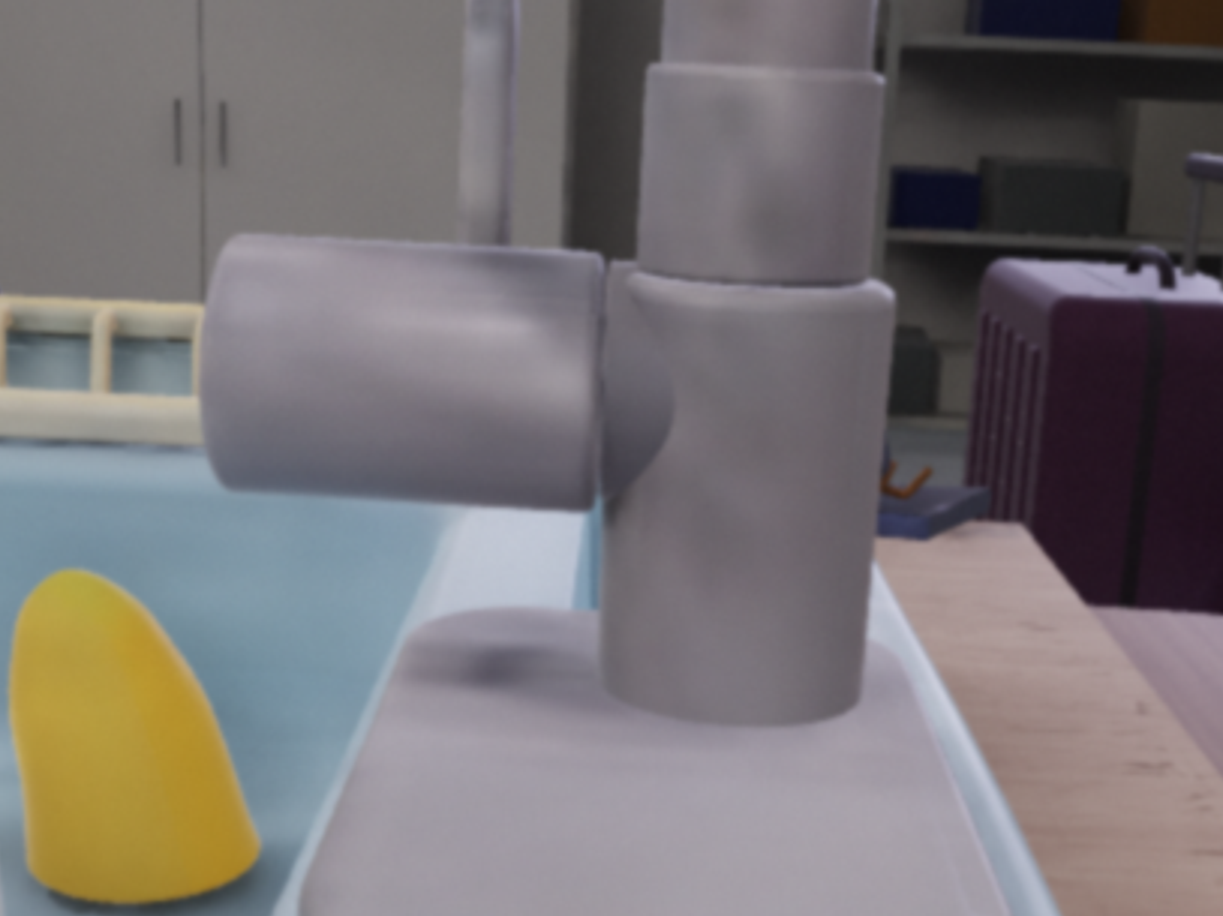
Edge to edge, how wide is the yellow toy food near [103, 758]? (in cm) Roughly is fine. About 3 centimeters
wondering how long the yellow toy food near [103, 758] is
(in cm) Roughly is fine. About 5 centimeters
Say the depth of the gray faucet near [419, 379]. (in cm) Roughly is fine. About 16 centimeters
